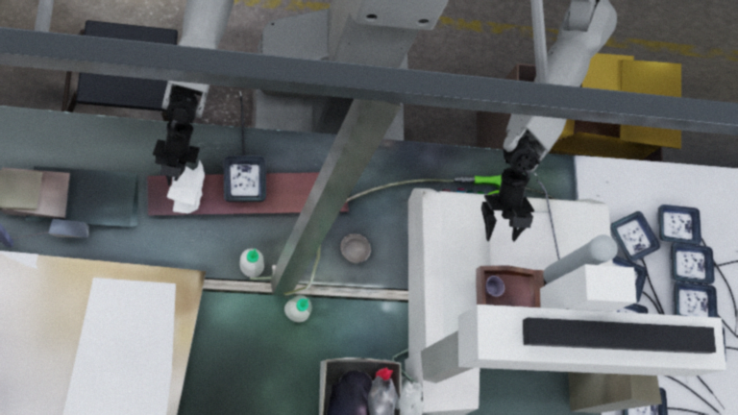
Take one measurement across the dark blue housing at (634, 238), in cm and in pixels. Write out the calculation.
Real size ≈ 11.9 cm
Opposite edges: (623, 218), (645, 256)
Size in the image = sqrt((645 - 623)^2 + (256 - 218)^2) = 44 px
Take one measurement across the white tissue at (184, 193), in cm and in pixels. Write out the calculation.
Real size ≈ 11.5 cm
Opposite edges: (181, 213), (188, 168)
Size in the image = sqrt((188 - 181)^2 + (213 - 168)^2) = 46 px
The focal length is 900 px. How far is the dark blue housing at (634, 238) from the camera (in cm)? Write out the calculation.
Depth = focal length * real size / size in the image = 900 * 11.9 / 44 = 243.4 cm
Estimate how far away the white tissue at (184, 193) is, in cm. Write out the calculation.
Depth = focal length * real size / size in the image = 900 * 11.5 / 46 = 225.0 cm
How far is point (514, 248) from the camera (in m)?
2.222
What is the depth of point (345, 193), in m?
1.424
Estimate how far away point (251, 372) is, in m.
2.192
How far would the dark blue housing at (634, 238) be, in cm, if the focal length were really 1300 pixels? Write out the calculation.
Depth = focal length * real size / size in the image = 1300 * 11.9 / 44 = 351.6 cm
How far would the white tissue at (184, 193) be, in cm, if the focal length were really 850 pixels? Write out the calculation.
Depth = focal length * real size / size in the image = 850 * 11.5 / 46 = 212.5 cm
